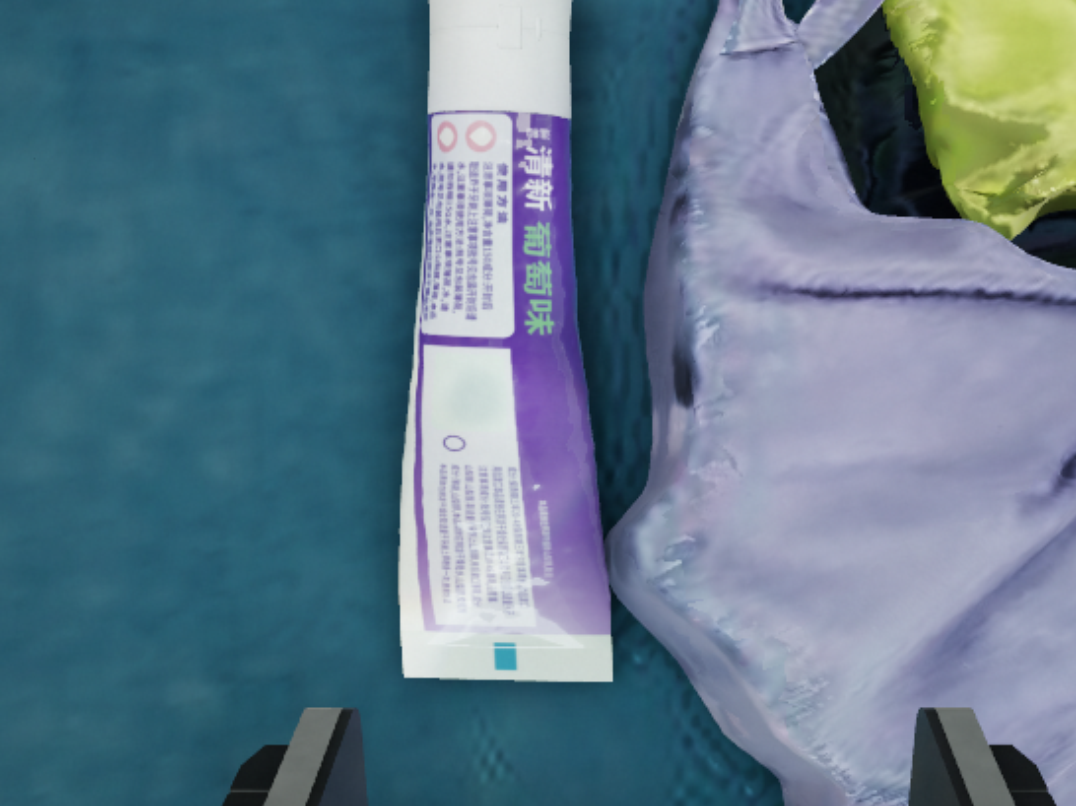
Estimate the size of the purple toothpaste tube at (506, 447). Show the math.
Physical size ≈ 13.3 cm
Opposite edges: (506, 110), (506, 679)
Size in the image = 679 - 110 = 569 px
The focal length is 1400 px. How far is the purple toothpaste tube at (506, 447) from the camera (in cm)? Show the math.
Distance = focal length × physical size / size in the image = 1400 × 13.3 / 569 = 32.7 cm
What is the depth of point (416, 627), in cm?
33.5
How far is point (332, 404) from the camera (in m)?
0.338
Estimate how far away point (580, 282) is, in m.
0.335
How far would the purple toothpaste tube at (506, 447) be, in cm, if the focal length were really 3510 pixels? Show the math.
Distance = focal length × physical size / size in the image = 3510 × 13.3 / 569 = 82.0 cm
